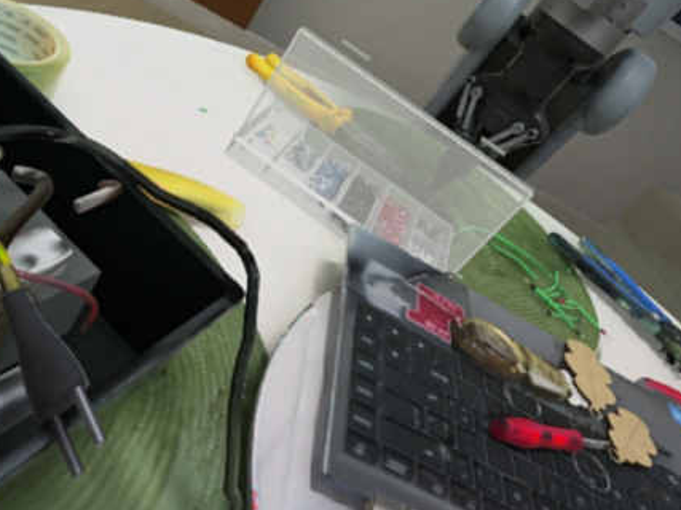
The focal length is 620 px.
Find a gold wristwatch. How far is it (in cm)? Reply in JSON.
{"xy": [488, 341], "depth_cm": 40.9}
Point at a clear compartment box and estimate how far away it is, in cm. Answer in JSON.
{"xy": [310, 115], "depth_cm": 48.3}
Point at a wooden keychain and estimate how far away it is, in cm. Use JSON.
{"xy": [582, 359], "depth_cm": 47.7}
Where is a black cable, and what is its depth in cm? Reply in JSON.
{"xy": [43, 383], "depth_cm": 18.5}
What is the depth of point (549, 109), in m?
0.944
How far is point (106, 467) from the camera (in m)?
0.280
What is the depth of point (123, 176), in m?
0.308
